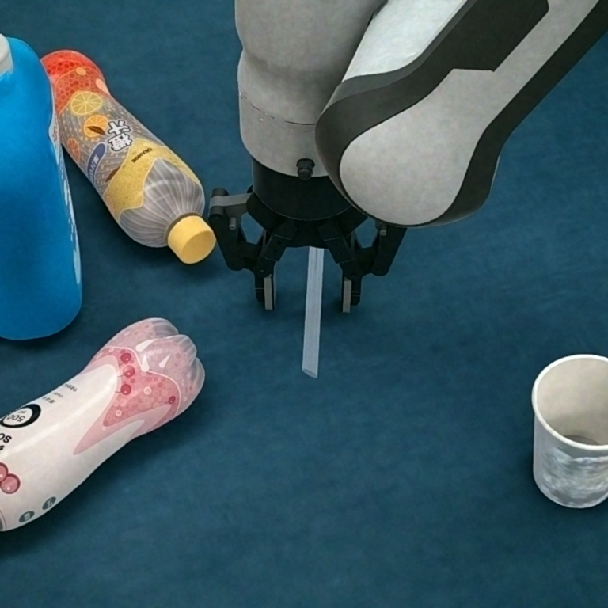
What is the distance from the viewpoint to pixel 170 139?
4.092 feet

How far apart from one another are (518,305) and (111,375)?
0.309 metres

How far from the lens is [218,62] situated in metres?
1.307

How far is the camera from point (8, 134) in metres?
0.980

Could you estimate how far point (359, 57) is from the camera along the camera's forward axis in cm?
85.1

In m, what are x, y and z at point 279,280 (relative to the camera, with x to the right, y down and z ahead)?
(-0.018, -0.017, 1.150)

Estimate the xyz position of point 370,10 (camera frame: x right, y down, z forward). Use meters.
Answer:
(0.038, -0.167, 0.885)

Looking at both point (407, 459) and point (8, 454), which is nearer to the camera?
point (8, 454)

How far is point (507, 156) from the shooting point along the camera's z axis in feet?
4.046

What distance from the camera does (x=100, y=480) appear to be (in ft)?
3.402

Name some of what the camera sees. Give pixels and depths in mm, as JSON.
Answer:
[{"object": "orange drink bottle", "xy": [140, 184], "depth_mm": 1127}, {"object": "clear straw", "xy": [313, 365], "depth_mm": 1086}]

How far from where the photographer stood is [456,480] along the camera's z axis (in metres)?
1.036

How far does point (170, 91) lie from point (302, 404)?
339 mm

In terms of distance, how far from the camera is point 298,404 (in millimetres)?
1077

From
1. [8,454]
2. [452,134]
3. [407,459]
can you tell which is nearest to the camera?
[452,134]

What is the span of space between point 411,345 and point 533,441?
4.52 inches

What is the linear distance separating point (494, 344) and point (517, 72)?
0.373 m

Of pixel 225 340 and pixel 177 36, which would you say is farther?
pixel 177 36
